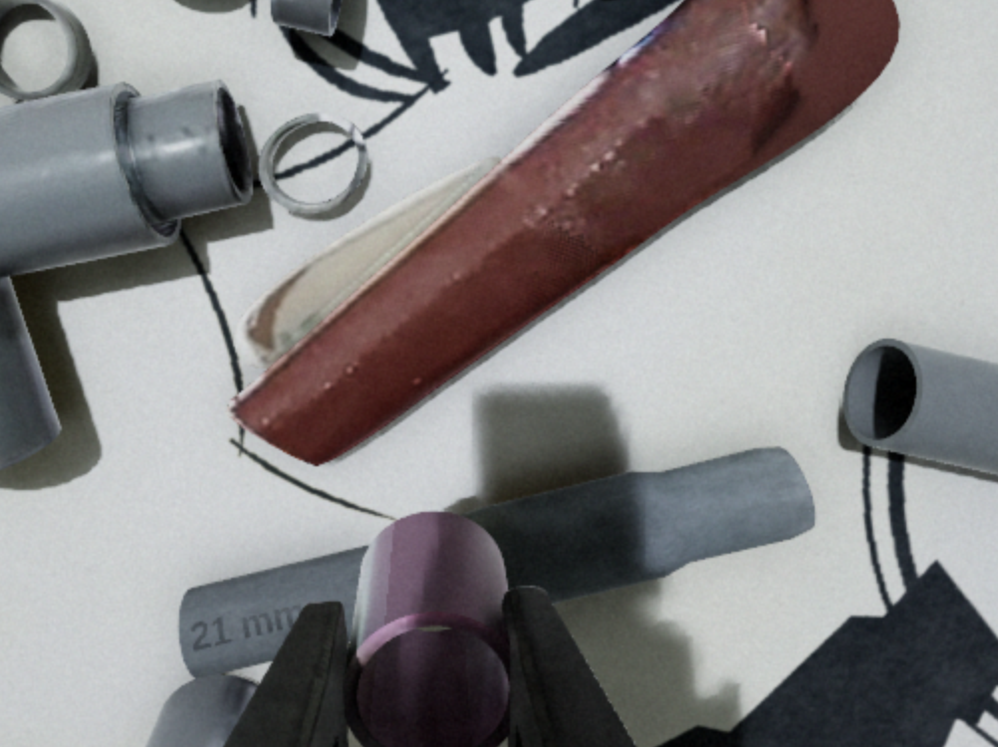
<question>How far does the hand need to go straight ahead to be even with the long gray pvc pipe at (608, 526), in cm?</question>
<answer>5.9 centimeters</answer>
<question>How far do the fingertips need to slide left or right to match up with the long gray pvc pipe at (608, 526), in cm?</question>
<answer>4.3 centimeters right</answer>
